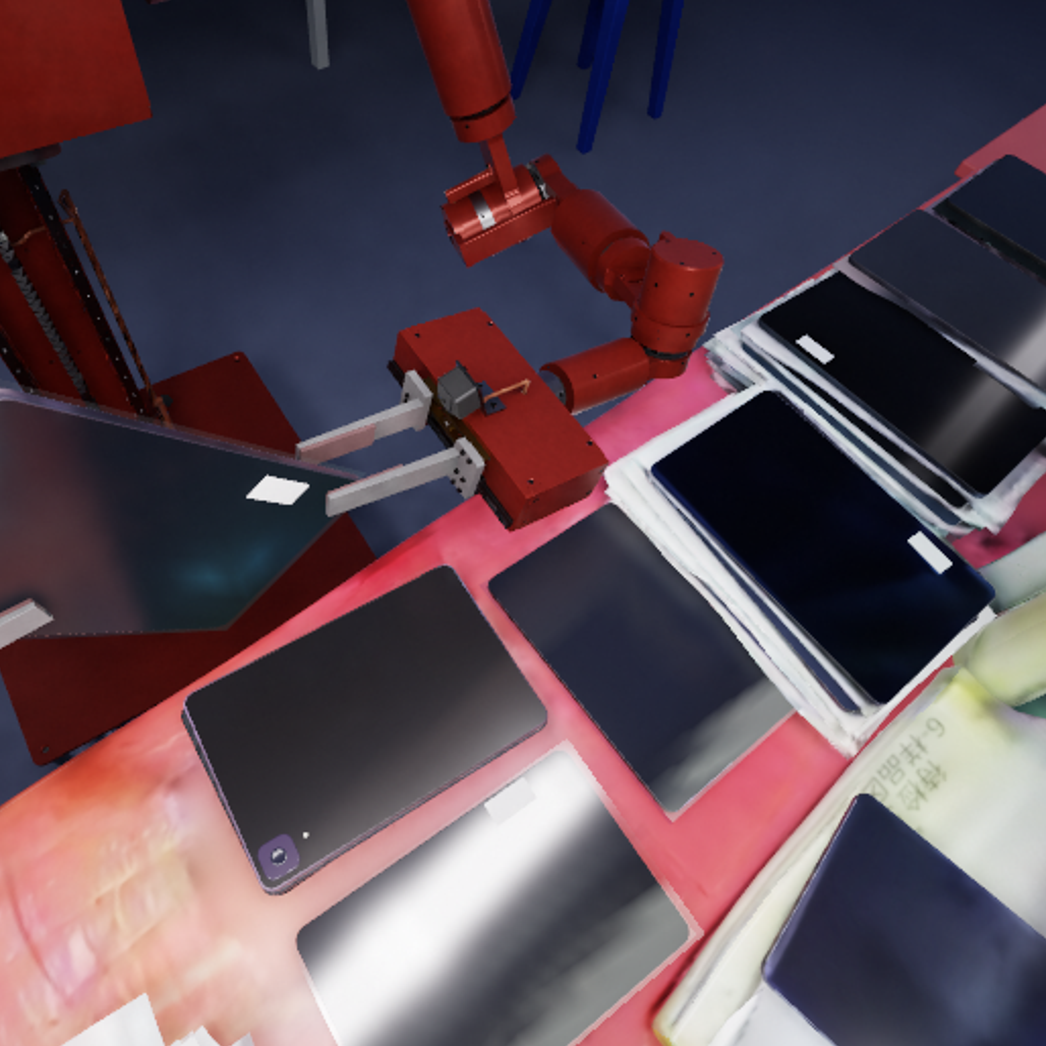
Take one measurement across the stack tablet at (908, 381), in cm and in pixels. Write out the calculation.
Physical size: about 29.7 cm
Opposite edges: (798, 292), (1034, 482)
Apparent size = sqrt((1034 - 798)^2 + (482 - 292)^2) = 303 px
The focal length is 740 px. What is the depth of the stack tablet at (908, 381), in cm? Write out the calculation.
Depth = focal length * physical size / apparent size = 740 * 29.7 / 303 = 72.5 cm
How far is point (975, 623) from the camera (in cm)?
66.3
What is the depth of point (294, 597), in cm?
117.1
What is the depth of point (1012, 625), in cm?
61.4
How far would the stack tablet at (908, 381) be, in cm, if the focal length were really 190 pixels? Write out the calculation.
Depth = focal length * physical size / apparent size = 190 * 29.7 / 303 = 18.6 cm
